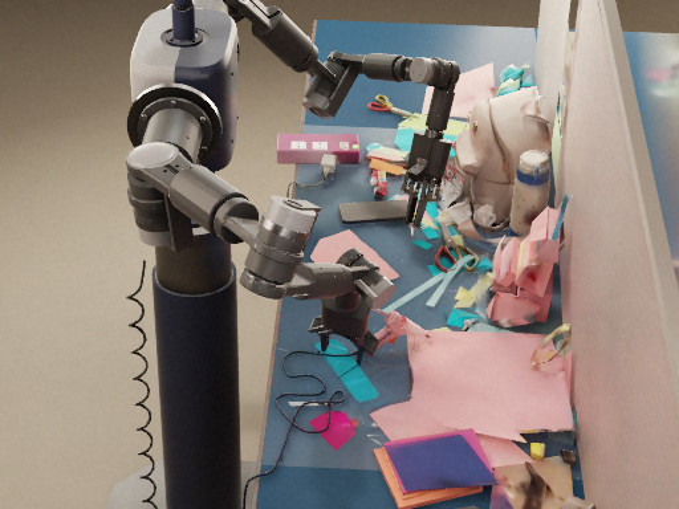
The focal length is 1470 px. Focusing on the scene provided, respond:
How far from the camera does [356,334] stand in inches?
106.54

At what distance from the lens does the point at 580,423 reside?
8.934ft

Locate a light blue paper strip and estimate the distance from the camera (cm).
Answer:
(393, 306), 309.2 cm

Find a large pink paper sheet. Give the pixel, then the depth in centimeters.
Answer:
(466, 382), 288.2 centimeters

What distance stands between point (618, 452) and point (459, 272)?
966 mm

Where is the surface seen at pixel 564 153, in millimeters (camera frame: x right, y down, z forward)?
(498, -225, 3249)

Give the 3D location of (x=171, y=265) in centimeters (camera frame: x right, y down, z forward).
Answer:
(-34.4, 2.3, 300.8)

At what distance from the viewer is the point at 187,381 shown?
10.344 feet

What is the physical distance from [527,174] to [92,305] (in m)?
1.64

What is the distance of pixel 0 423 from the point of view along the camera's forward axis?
152.60 inches

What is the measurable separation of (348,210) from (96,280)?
1298 millimetres

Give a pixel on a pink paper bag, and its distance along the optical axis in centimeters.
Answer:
(537, 275), 298.9 centimeters

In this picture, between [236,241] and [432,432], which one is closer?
[236,241]

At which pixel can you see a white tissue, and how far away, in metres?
(456, 215), 3.362 metres

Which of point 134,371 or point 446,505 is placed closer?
point 446,505

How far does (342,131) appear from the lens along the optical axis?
3713 mm

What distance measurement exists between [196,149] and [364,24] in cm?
170.3

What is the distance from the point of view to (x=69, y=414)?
3.91 meters

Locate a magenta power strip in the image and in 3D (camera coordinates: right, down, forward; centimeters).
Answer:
(344, 146), at (1.1, -26.3, 356.8)

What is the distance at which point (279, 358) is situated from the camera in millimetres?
2940

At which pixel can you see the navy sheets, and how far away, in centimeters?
(427, 465), 265.2 centimeters

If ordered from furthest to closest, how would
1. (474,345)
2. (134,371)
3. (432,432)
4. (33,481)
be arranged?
(134,371)
(33,481)
(474,345)
(432,432)

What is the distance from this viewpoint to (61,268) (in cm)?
447.6
